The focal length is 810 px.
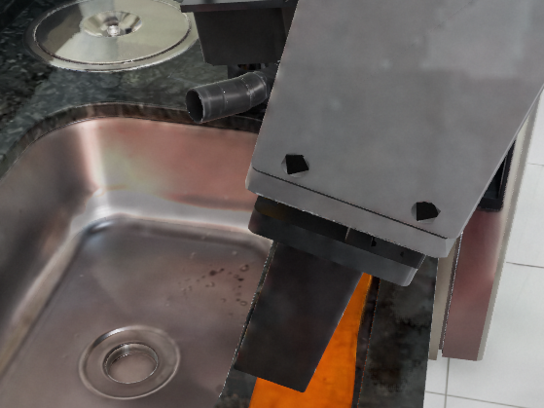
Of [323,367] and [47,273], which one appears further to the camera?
[47,273]

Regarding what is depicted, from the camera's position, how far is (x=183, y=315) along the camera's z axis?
91.2 centimetres

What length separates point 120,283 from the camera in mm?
953

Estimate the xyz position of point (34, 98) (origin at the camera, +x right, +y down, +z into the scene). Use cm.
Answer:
(-27.8, -12.2, 96.9)

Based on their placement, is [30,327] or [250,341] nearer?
[250,341]

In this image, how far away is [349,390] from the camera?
60.8cm

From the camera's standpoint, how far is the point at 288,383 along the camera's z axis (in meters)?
0.237

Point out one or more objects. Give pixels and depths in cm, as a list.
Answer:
- round metal lid (152,34): 108.3 cm

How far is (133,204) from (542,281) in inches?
53.75

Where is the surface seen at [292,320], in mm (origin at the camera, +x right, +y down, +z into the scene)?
(6, 32, 218)

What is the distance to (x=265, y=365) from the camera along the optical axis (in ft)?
0.767

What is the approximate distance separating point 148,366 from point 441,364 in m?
1.117

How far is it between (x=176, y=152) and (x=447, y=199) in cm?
84.4

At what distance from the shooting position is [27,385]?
2.726 ft

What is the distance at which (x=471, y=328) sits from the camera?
67.37 inches

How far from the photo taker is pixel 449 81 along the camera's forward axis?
13.8cm

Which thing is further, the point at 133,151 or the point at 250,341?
the point at 133,151

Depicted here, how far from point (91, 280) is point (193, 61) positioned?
0.998 ft
